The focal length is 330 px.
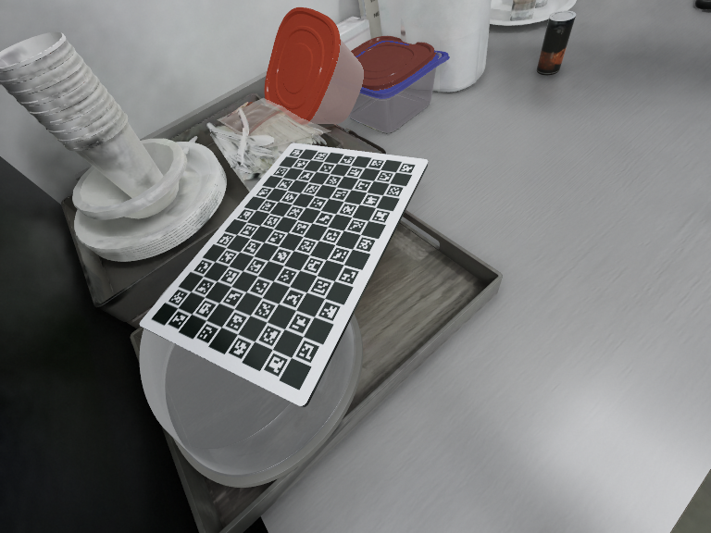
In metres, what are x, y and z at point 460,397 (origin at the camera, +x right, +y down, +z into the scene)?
(0.106, 0.132, 0.331)

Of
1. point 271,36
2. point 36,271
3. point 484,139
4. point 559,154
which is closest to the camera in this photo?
point 36,271

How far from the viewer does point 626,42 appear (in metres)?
0.64

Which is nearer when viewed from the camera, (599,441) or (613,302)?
(599,441)

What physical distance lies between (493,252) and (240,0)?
58.3cm

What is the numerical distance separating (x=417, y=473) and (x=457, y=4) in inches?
26.18

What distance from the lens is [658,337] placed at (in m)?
0.33

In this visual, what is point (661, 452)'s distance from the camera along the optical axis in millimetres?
277

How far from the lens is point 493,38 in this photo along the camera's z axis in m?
0.75

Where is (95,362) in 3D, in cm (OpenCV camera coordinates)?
(-25.9, 9.5, 32.8)

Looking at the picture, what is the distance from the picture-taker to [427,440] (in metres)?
0.32

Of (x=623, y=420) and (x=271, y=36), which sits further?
(x=271, y=36)

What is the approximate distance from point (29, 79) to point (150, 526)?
1.427 ft

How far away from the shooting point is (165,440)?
0.34 metres

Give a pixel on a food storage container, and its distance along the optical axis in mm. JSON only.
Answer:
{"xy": [345, 69], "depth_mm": 498}

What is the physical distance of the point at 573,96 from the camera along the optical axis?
57.5 cm

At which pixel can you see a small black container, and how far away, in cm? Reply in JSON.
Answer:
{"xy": [557, 50], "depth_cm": 58.8}

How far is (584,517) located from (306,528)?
0.756 feet

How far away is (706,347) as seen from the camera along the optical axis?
0.32m
